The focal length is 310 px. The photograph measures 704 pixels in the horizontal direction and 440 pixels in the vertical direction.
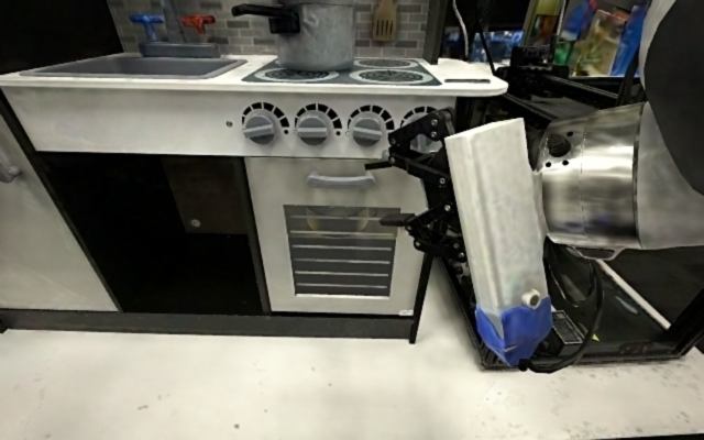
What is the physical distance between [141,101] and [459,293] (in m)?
0.717

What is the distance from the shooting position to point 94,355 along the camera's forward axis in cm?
64.2

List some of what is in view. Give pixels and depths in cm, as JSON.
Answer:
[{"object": "wooden spatula", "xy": [388, 13], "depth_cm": 56.5}, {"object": "hob knob", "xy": [316, 127], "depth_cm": 41.2}]

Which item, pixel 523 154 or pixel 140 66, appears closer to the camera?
pixel 523 154

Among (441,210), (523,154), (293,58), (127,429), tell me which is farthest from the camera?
(127,429)

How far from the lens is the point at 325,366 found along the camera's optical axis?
2.066 feet

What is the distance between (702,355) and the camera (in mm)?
662

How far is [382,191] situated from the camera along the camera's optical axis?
48.1 cm

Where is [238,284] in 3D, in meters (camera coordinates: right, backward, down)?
(-0.257, -0.707, 0.145)

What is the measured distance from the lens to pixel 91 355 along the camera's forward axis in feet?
2.106

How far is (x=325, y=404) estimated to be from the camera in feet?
1.871

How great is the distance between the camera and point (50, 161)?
1.554 ft

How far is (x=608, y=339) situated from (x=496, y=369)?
0.732 feet

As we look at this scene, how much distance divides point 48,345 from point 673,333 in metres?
1.282

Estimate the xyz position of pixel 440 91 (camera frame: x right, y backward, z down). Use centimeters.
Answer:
(10.8, -38.3, -15.6)

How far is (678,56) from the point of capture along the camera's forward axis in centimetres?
10.5

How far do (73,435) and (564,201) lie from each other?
77.6 centimetres

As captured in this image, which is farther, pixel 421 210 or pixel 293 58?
pixel 421 210
